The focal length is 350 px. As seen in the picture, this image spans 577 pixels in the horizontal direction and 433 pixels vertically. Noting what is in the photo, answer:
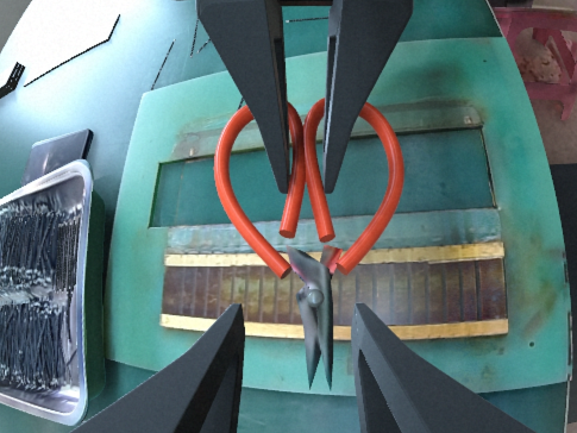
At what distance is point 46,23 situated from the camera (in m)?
0.642

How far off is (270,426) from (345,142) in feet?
0.731

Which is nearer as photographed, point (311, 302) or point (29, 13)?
point (311, 302)

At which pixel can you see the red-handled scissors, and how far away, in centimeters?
[319, 287], 12.3 centimeters

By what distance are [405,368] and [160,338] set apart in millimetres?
264

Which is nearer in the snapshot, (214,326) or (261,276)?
(214,326)

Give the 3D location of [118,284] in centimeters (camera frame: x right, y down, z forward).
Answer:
(-16.5, 6.6, 31.1)

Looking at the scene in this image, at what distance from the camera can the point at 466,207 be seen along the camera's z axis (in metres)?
0.238

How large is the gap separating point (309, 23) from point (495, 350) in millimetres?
351

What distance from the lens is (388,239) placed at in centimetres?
24.4

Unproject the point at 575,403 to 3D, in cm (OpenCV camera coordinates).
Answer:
(61.8, 41.1, 50.7)

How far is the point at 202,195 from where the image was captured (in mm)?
314

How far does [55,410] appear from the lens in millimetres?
246

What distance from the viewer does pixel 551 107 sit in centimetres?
93.3

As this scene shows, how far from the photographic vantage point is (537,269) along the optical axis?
203 millimetres

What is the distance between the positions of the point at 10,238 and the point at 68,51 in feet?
1.220

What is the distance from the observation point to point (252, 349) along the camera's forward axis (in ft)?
0.828

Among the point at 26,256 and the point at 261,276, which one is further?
the point at 26,256
